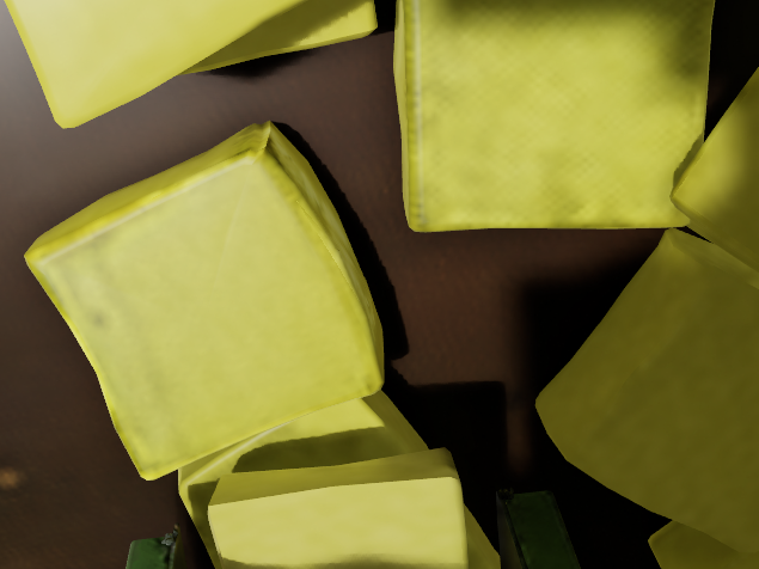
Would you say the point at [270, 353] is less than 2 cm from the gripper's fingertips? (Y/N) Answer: N
